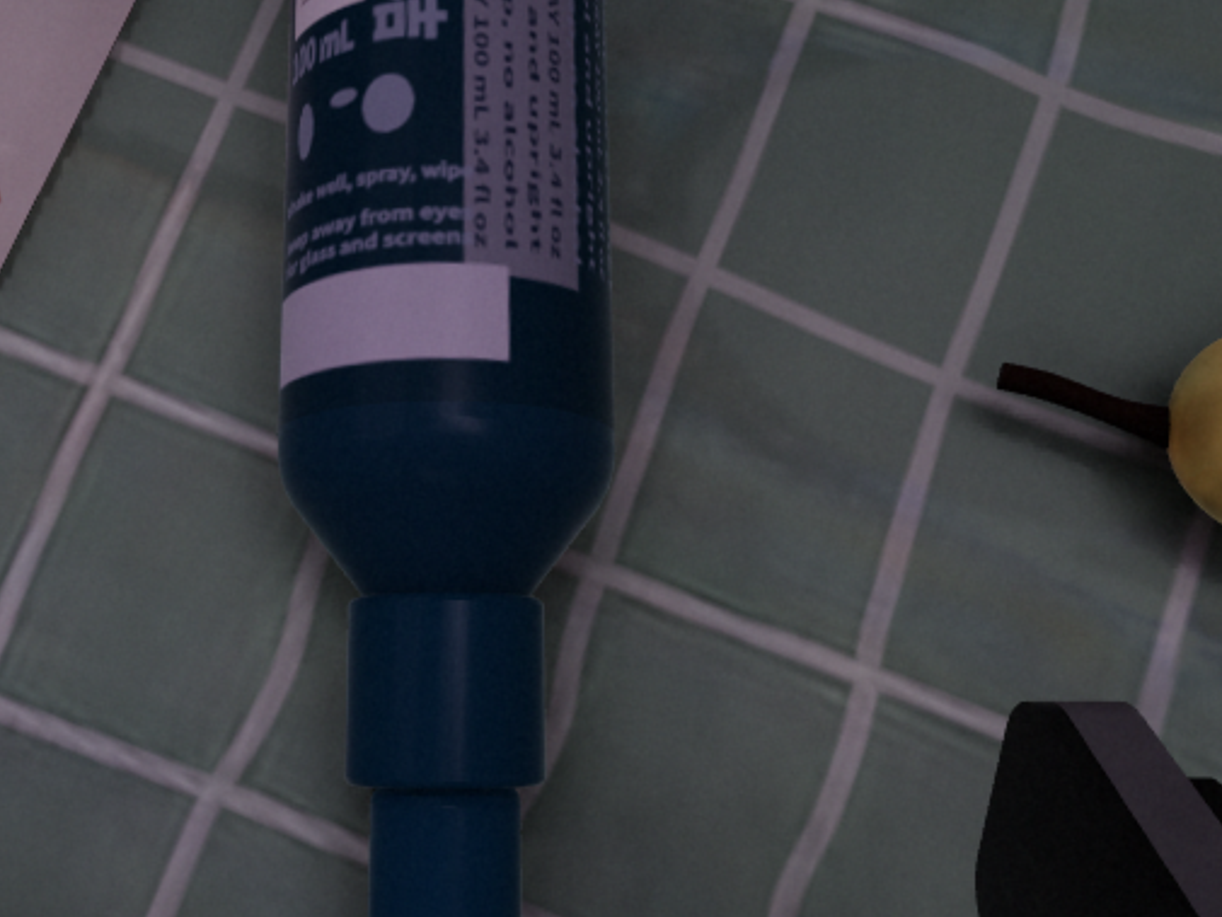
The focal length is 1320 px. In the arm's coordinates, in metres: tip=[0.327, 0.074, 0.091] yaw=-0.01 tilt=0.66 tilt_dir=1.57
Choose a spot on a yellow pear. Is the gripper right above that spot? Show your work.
Yellow pear: at (1201, 427)
Where the gripper would land: (441, 737)
Error right in the image: about 0.096 m
Error up in the image: about 0.038 m
Image right, in the arm's axes = (cos(yaw), sin(yaw)) = (cos(-0.01), sin(-0.01)) = (1.000, -0.010)
Image up, in the arm's axes = (-sin(yaw), cos(yaw)) = (0.010, 1.000)
Move = error right * image right + error up * image up = 0.096 * (1.000, -0.010) + 0.038 * (0.010, 1.000) = (0.096, 0.037) m
Goal = tip + move = (0.327, 0.074) + (0.096, 0.037) = (0.423, 0.111) m
Length of the move = sqrt(0.096^2 + 0.037^2) = 0.103 m
Lined up (within 0.02 m)? 0.103 >= 0.02, so no
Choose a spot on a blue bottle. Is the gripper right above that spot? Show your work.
Blue bottle: at (463, 148)
Where the gripper would land: (441, 737)
Error right in the image: about 0.002 m
Error up in the image: about 0.066 m
Image right, in the arm's axes = (cos(yaw), sin(yaw)) = (cos(-0.01), sin(-0.01)) = (1.000, -0.010)
Image up, in the arm's axes = (-sin(yaw), cos(yaw)) = (0.010, 1.000)
Move = error right * image right + error up * image up = 0.002 * (1.000, -0.010) + 0.066 * (0.010, 1.000) = (0.003, 0.066) m
Goal = tip + move = (0.327, 0.074) + (0.003, 0.066) = (0.330, 0.140) m
Length of the move = sqrt(0.003^2 + 0.066^2) = 0.066 m
Lined up (within 0.02 m)? 0.066 >= 0.02, so no
